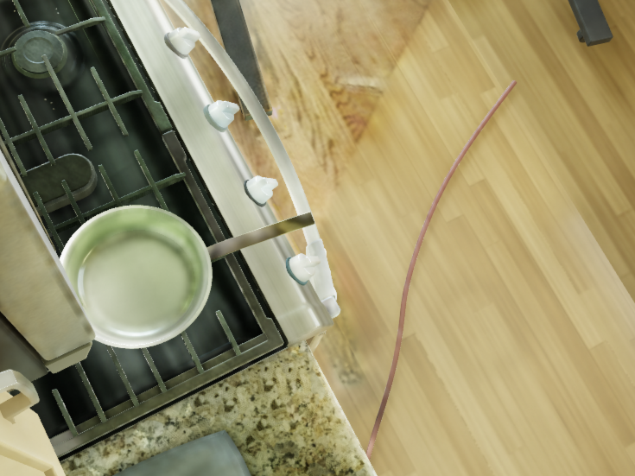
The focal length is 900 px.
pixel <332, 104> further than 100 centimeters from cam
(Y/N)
Y
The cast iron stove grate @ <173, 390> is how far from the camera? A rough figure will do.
129 centimeters
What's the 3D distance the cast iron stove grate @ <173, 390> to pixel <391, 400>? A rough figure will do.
107 centimeters
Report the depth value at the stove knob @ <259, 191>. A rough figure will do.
140 centimeters
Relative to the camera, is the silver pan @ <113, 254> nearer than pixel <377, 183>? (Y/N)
Y
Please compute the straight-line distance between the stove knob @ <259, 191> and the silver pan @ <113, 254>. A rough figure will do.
24 centimeters
